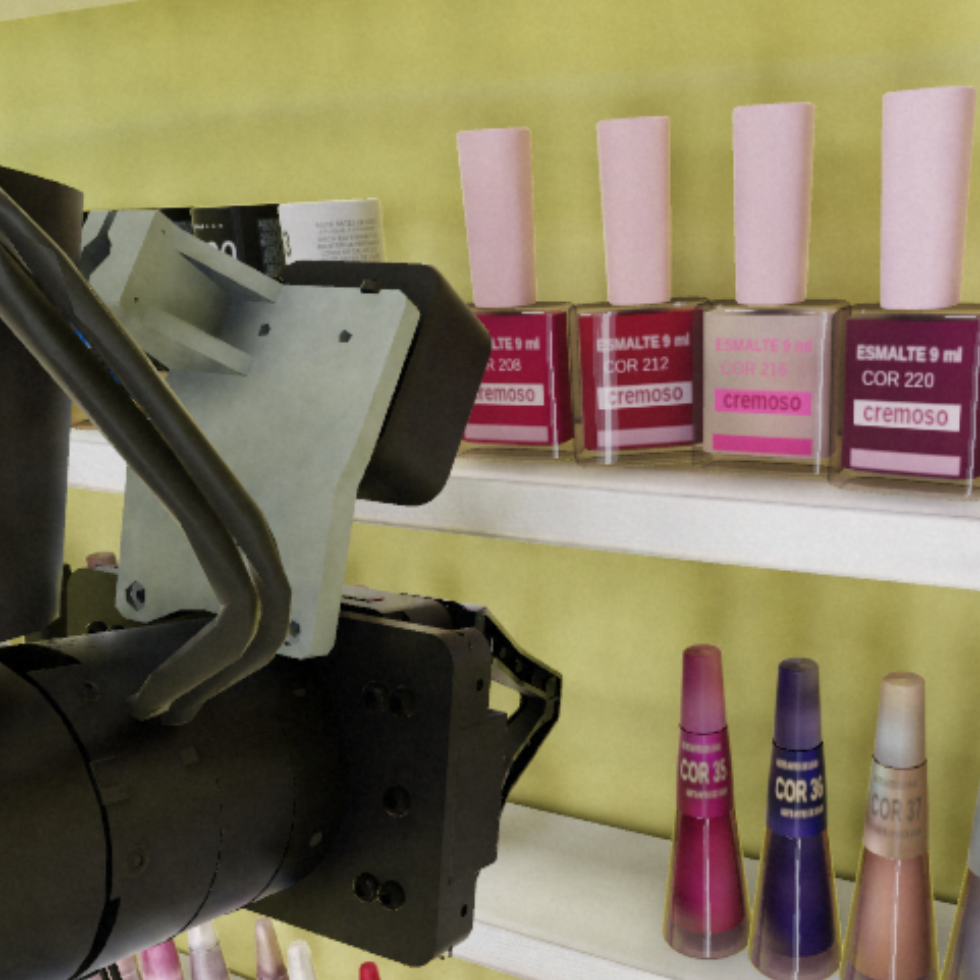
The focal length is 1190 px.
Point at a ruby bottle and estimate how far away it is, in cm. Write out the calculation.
Pixel: (644, 384)
Endpoints: (638, 118), (638, 466)
Apparent span = 466 − 118 = 348 px
Physical span ≈ 8.1 cm
Depth = focal length × physical span / apparent span = 1190 × 8.1 / 348 = 27.7 cm
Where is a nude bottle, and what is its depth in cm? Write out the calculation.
Pixel: (742, 341)
Endpoints: (759, 475), (784, 104)
Apparent span = √((784 − 759)² + (475 − 104)²) = 372 px
Physical span ≈ 8.1 cm
Depth = focal length × physical span / apparent span = 1190 × 8.1 / 372 = 25.9 cm
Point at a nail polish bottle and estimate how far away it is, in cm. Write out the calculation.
Pixel: (926, 388)
Endpoints: (916, 496), (927, 87)
Apparent span = √((927 − 916)² + (496 − 87)²) = 409 px
Physical span ≈ 8.1 cm
Depth = focal length × physical span / apparent span = 1190 × 8.1 / 409 = 23.6 cm
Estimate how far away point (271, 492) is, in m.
0.21
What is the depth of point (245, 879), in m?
0.21
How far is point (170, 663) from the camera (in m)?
0.18
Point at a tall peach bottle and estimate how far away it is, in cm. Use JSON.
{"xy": [899, 811], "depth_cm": 30.2}
